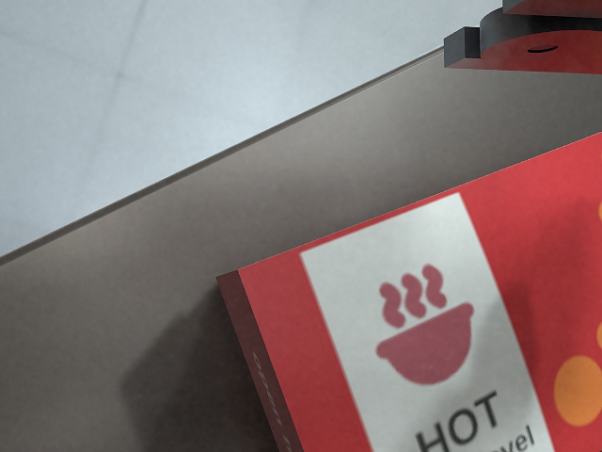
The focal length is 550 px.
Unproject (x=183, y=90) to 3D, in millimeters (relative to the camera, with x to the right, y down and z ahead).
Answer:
(-217, -251, 1020)

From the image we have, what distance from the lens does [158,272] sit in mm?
206

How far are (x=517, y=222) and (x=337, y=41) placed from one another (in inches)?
40.29

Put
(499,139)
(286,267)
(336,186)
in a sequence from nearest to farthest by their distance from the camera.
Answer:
(286,267)
(336,186)
(499,139)

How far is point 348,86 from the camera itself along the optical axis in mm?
1136

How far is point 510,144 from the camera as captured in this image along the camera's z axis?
0.877ft

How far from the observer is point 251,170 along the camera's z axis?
0.223 metres

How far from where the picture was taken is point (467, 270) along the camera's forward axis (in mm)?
180

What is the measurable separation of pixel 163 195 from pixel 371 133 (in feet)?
0.311

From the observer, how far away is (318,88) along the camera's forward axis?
1.112m

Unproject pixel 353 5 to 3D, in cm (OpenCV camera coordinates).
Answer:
(11.1, -47.0, 116.2)

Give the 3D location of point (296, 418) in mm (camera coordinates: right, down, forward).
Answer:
(-1, 55, 157)

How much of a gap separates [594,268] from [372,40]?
105.5 centimetres

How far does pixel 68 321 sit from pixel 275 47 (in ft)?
3.209

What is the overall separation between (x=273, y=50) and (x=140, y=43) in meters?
0.253

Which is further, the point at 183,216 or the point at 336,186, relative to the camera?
the point at 336,186

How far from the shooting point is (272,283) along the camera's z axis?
0.160 metres

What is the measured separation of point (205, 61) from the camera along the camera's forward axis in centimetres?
104.0

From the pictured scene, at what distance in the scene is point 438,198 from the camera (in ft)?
0.597

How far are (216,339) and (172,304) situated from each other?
0.071ft

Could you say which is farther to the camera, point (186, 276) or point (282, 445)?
point (186, 276)

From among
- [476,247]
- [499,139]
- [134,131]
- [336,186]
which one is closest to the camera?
[476,247]
